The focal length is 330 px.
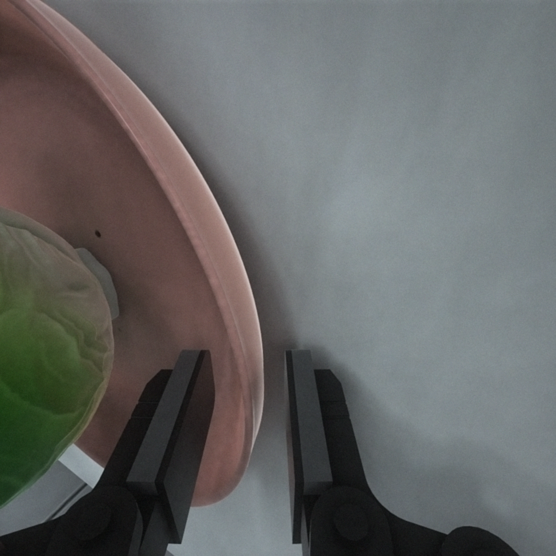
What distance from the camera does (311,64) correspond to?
6.8cm

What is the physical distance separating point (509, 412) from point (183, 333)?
0.104 metres

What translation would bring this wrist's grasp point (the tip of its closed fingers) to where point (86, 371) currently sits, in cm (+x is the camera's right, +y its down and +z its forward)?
(-4.8, -0.3, 0.9)

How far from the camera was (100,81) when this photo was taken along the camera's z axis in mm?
61

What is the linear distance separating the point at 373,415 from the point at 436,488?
2.9cm

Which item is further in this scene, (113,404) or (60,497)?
(60,497)

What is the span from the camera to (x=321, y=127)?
0.072 meters

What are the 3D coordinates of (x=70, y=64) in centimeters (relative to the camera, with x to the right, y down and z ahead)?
(-5.4, -5.6, 8.6)

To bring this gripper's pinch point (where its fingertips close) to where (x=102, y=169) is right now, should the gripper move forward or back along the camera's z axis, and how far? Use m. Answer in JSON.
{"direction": "forward", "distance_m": 0.020}

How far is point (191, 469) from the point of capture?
0.245 ft

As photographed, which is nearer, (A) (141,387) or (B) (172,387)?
(B) (172,387)

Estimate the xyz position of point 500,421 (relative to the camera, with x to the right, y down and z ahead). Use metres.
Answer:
(0.054, 0.035, 0.080)

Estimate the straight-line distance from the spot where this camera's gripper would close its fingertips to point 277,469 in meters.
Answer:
0.074

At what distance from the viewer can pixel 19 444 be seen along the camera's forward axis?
8.3 cm

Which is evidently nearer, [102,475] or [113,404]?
[102,475]

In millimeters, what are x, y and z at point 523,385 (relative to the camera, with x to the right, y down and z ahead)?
(55, 24, 74)

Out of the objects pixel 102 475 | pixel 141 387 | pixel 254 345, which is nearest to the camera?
pixel 102 475

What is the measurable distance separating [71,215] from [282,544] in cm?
18.6

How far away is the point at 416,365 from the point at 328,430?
30 mm

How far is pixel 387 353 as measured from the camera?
0.088 m

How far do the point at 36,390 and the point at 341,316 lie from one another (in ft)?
0.265

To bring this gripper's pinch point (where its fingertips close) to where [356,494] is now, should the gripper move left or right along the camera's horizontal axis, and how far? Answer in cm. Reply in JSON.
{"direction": "right", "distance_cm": 2.2}

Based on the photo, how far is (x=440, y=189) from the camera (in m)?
0.065

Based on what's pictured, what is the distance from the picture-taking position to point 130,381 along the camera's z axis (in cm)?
17.0

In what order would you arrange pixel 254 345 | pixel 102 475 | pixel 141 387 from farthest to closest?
pixel 141 387
pixel 254 345
pixel 102 475

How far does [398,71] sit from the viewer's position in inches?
2.39
